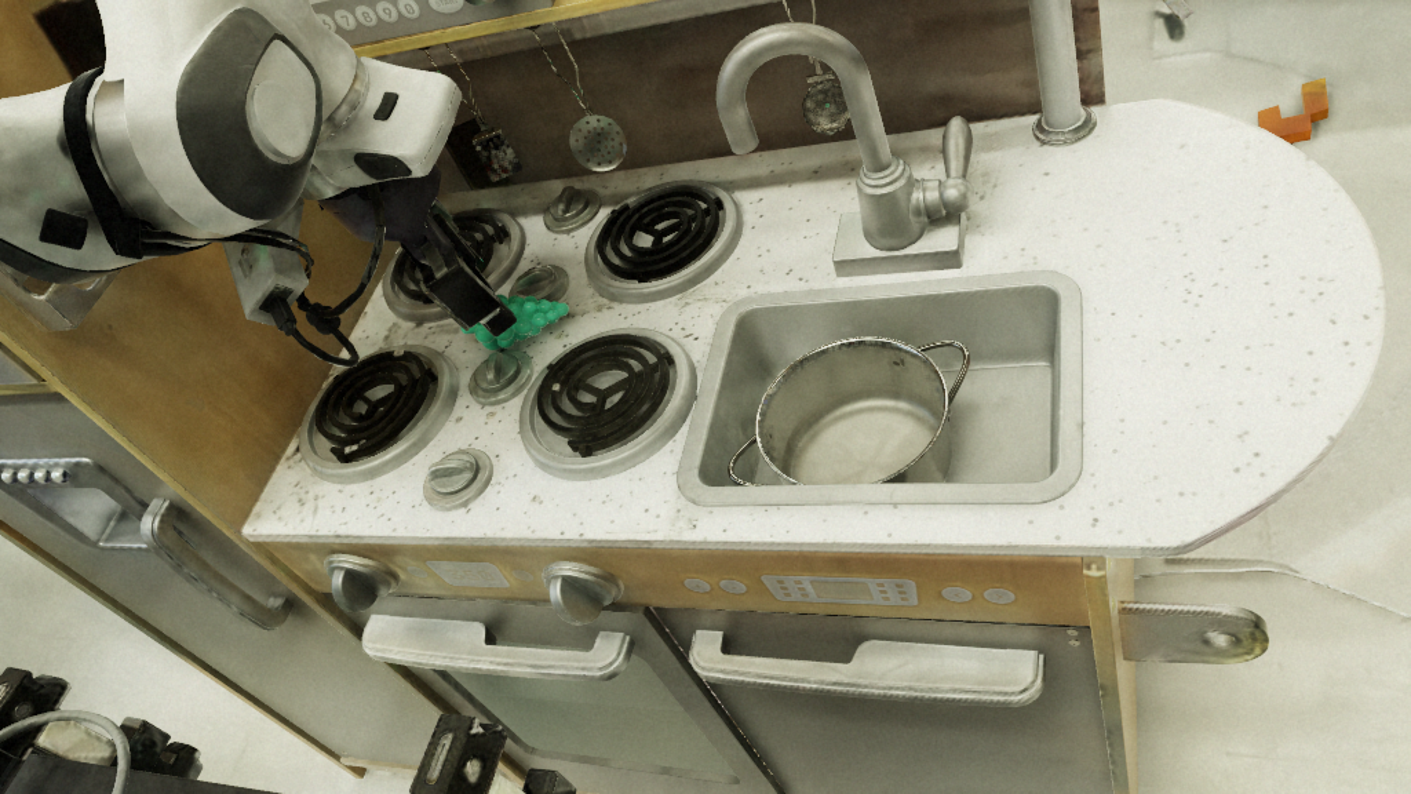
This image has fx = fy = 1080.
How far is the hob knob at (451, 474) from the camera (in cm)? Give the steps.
True size ≈ 3.7 cm
Edge pixels: (431, 487), (476, 460)
Size in the image = √((476 − 431)² + (487 − 460)²) = 52 px
Depth = focal length × true size ÷ size in the image = 1080 × 3.7 ÷ 52 = 76.8 cm
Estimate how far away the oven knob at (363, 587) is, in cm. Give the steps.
True size ≈ 4.2 cm
Edge pixels: (332, 587), (390, 587)
Size in the image = 390 − 332 = 58 px
Depth = focal length × true size ÷ size in the image = 1080 × 4.2 ÷ 58 = 78.2 cm
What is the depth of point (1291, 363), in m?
0.617
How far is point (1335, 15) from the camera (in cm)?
163.0
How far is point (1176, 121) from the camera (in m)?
0.774
